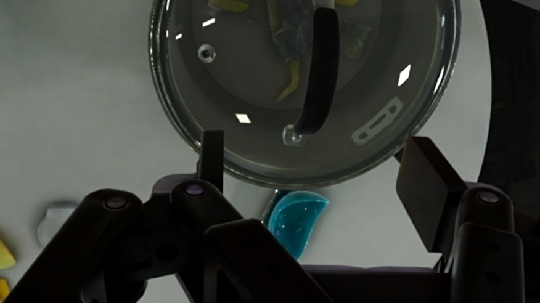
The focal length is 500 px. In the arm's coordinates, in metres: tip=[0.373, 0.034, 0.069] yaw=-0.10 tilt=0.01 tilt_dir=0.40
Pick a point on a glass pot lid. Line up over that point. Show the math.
Glass pot lid: at (360, 2)
Spot straight below the gripper: (280, 58)
Error right in the picture ≈ 0.039 m
Error up in the picture ≈ 0.030 m
Picture right, in the arm's axes = (cos(yaw), sin(yaw)) = (cos(-0.10), sin(-0.10)) = (0.995, -0.100)
Picture up, in the arm's axes = (-sin(yaw), cos(yaw)) = (0.100, 0.995)
Move = error right × picture right + error up × picture up = 0.039 × (0.995, -0.100) + 0.030 × (0.100, 0.995) = (0.042, 0.026) m
Goal = tip + move = (0.373, 0.034) + (0.042, 0.026) = (0.415, 0.060) m
Distance to move = √(0.042² + 0.026²) = 0.049 m
Already lined up (within 0.02 m)? 0.049 ≥ 0.02, so no
